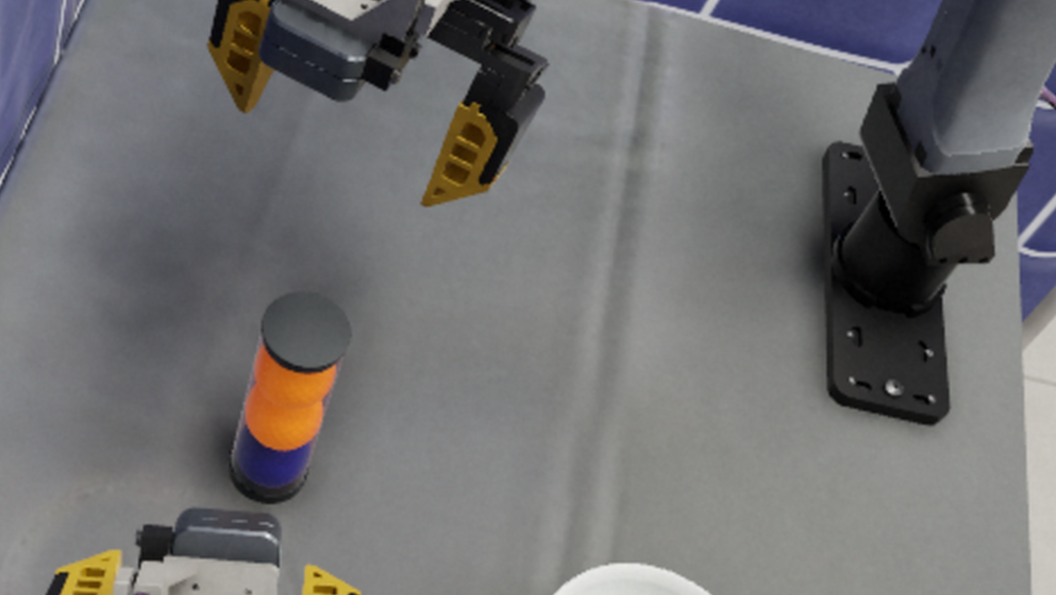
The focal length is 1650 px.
Planning a pinch grasp on the black round tube cap at (298, 339): how wide is it? [centimeters]

About 4.2 cm.

Distance of the clear plastic tube at (253, 466) from the lens? [centimeters]

It's 83.0 cm away.

